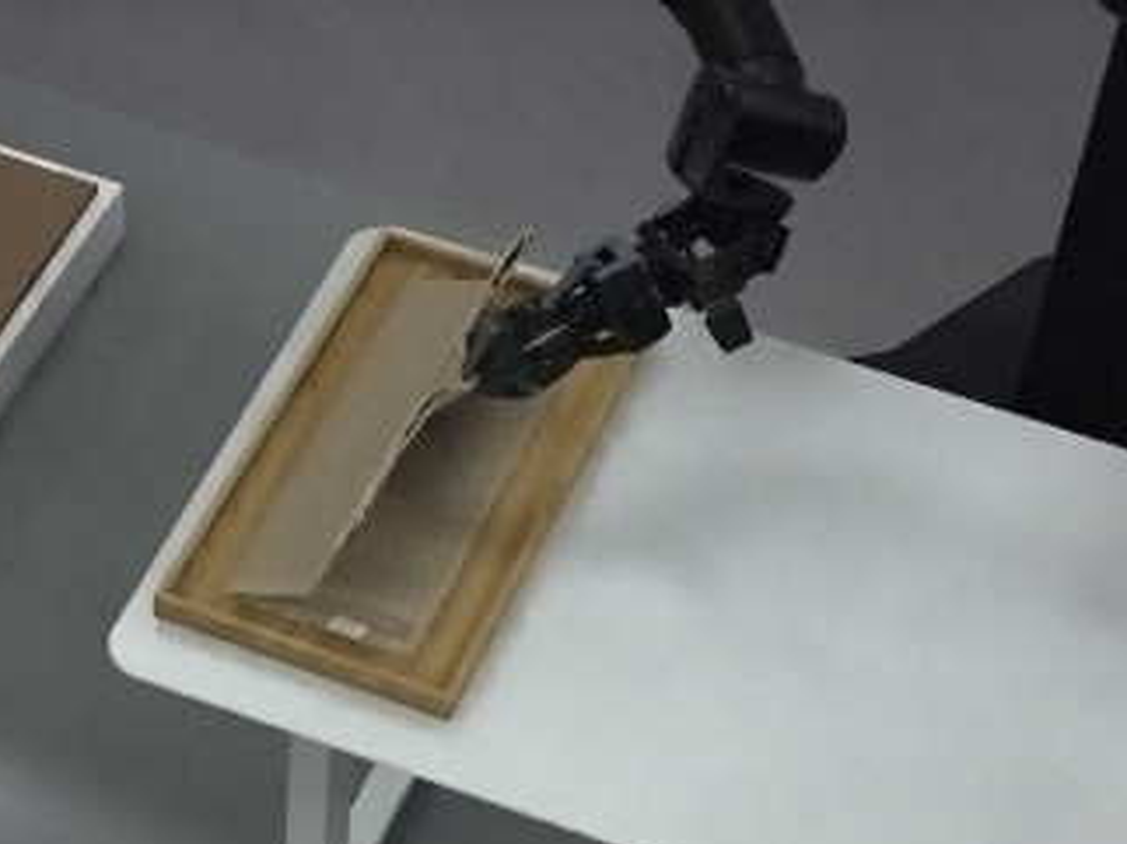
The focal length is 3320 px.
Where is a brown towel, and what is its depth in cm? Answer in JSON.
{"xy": [351, 558], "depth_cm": 272.3}
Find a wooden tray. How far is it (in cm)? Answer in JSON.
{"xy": [512, 516], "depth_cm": 277.7}
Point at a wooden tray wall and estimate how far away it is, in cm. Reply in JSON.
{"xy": [505, 597], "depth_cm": 269.7}
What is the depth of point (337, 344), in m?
2.890
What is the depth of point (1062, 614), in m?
2.760
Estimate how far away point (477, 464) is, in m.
2.797
